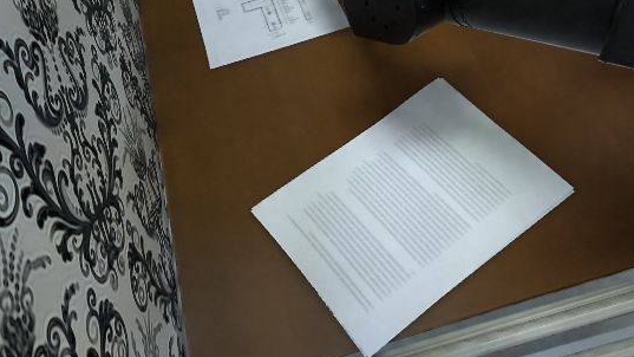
Find how much deeper point (543, 341) is than point (530, 115) in this image.
Answer:
The front-to-back separation from point (530, 115) back to point (543, 341) is 57 cm.
What distance is there between point (530, 115) and point (234, 247)?
Answer:
The direct distance between point (530, 115) and point (234, 247) works out to 39 cm.
How far does point (425, 21) sit from point (301, 31)?
Answer:
Point (301, 31) and point (425, 21) are 30 cm apart.
Do you think point (301, 31) or point (314, 333) is closer to the camera?
Answer:
Between point (301, 31) and point (314, 333), the one closer to the camera is point (314, 333).
how far point (543, 341) from point (314, 333)
Answer:
A straight line from point (543, 341) to point (314, 333) would be 90 cm long.
Could you figure out which of point (425, 21) and point (234, 247) is farther away?
Answer:
For point (425, 21) versus point (234, 247), the deeper object is point (234, 247).
